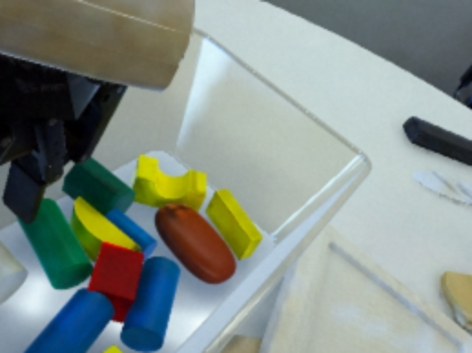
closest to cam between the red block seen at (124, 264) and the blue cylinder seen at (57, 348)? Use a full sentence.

In the depth comparison of the red block seen at (124, 264) and the blue cylinder seen at (57, 348), the closer one is the blue cylinder.

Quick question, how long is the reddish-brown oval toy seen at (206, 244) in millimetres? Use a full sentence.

Taking its longest dimension, the reddish-brown oval toy seen at (206, 244) measures about 80 millimeters.

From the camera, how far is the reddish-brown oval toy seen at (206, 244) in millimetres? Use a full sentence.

From the lens, the reddish-brown oval toy seen at (206, 244) is about 392 millimeters away.

